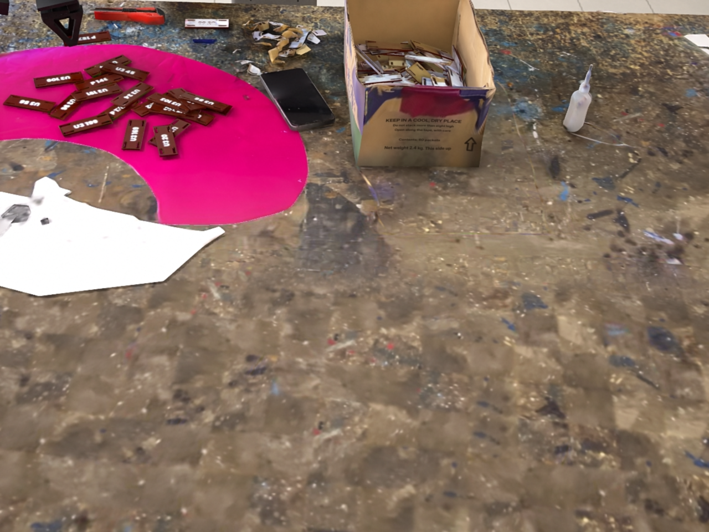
- measured depth of the black smartphone near x=310, y=113: 1.62 m.
- point x=10, y=112 distance to camera: 1.59 m.
- the white paper near x=86, y=243 distance from viewpoint: 1.37 m.
- 3D dist point x=129, y=70 to the black smartphone near x=310, y=113: 0.33 m.
- line length point x=10, y=112 to the white paper near x=86, y=243: 0.36 m.
- depth to point x=350, y=46: 1.57 m.
- camera-to-point x=129, y=70 distance: 1.69 m.
- point x=148, y=97 distance to camera: 1.63 m.
